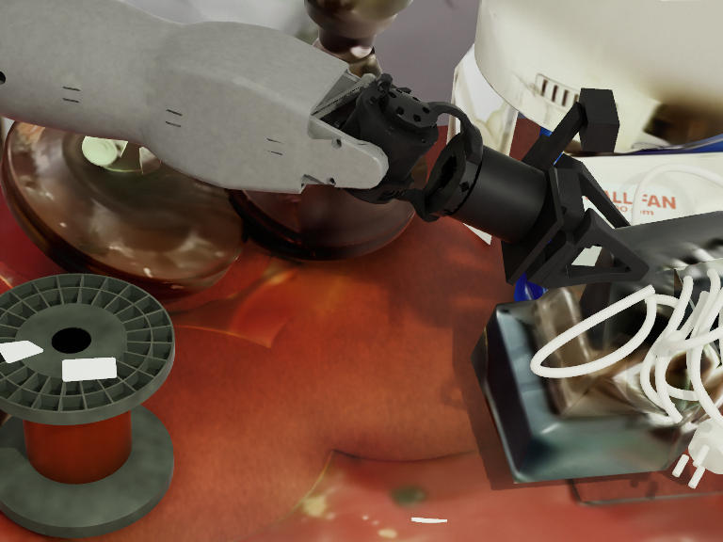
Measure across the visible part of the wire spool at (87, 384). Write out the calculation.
Actual size ≈ 19.7 cm
Edge pixels: (87, 274), (87, 537)
Size in pixels = 537 - 274 = 263 px
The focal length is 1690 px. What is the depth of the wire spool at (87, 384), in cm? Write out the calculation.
Distance from the camera = focal length * actual size / size in pixels = 1690 * 19.7 / 263 = 126.6 cm
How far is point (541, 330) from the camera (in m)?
1.323
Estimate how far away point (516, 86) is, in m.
1.345
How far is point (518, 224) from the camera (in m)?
1.192
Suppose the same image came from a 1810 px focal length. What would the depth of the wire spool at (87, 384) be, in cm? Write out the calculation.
Distance from the camera = focal length * actual size / size in pixels = 1810 * 19.7 / 263 = 135.6 cm
